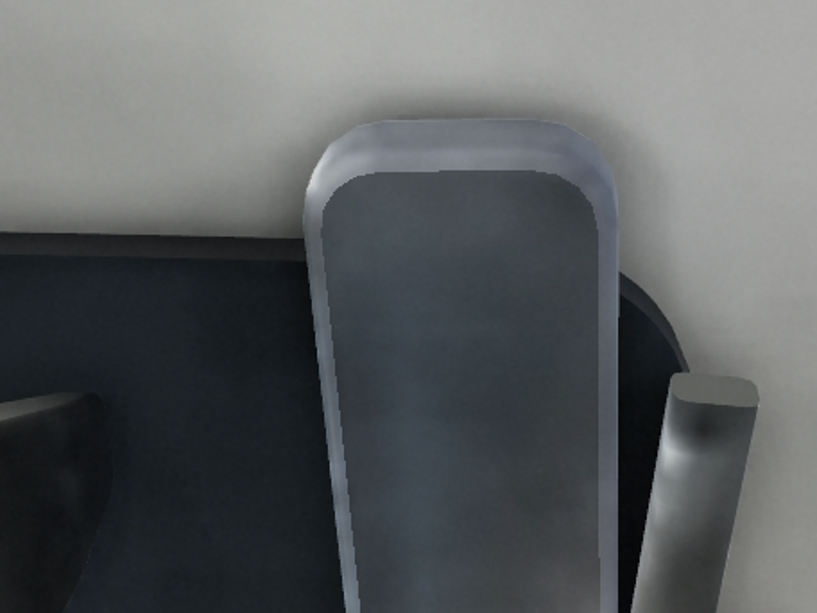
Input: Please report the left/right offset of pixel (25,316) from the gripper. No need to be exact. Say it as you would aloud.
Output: Left five centimetres.
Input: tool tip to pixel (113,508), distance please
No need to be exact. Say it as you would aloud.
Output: Five centimetres.
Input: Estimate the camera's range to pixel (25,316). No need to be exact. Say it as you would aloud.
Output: Seventeen centimetres.
